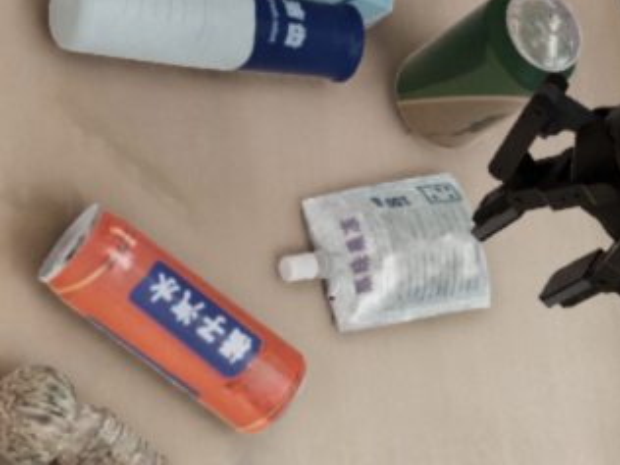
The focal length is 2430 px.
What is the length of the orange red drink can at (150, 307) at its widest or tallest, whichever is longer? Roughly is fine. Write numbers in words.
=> Fifteen centimetres.
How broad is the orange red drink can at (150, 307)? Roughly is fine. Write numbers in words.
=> Five centimetres.
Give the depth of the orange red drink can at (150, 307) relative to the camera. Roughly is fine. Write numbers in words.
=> One hundred twenty-five centimetres.
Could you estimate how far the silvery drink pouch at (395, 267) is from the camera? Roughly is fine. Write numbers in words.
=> One hundred thirty-eight centimetres.
